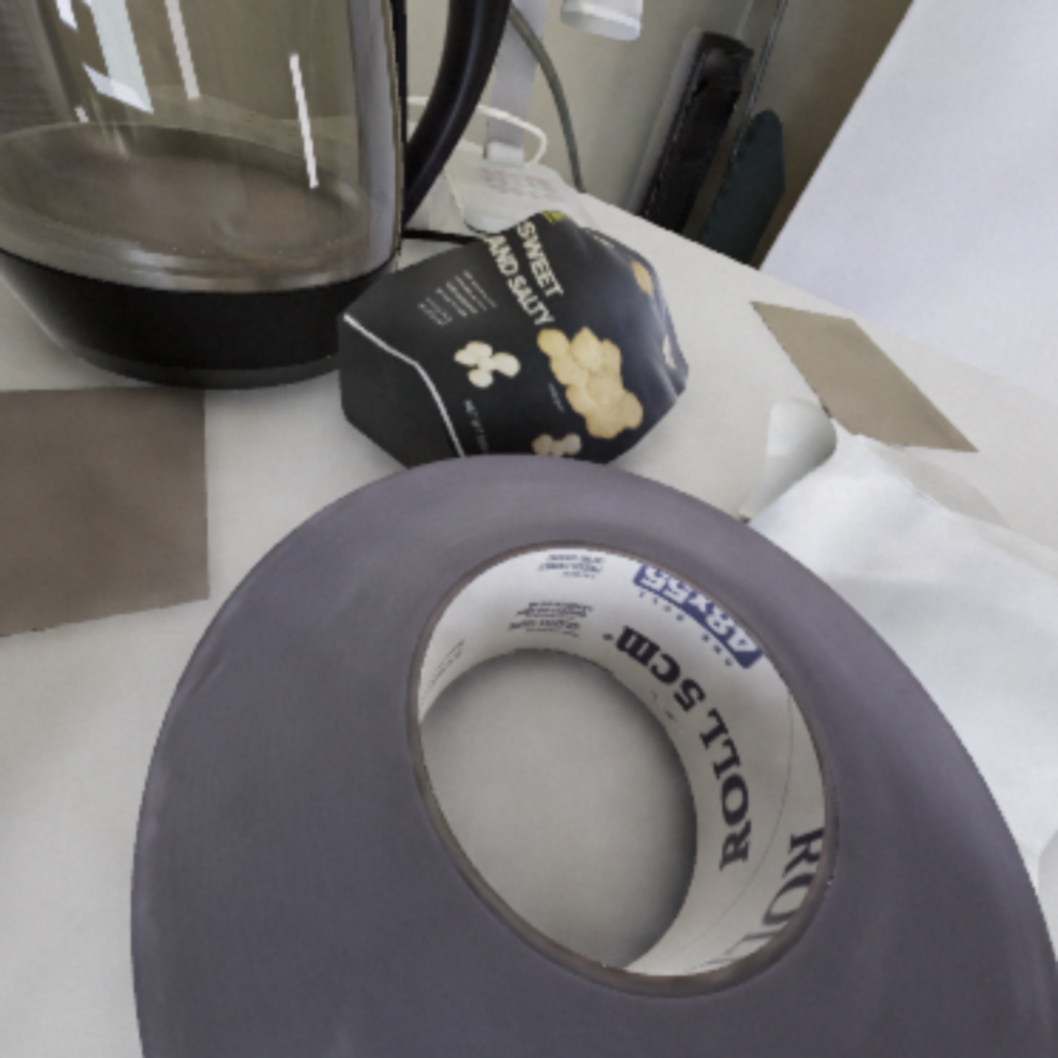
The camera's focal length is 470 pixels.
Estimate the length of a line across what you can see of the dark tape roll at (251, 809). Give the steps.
Real size ≈ 14.6 cm
Opposite edges: (147, 773), (981, 773)
Size in the image = 981 - 147 = 834 px
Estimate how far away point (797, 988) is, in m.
0.064
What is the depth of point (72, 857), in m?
0.101
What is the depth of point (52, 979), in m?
0.090
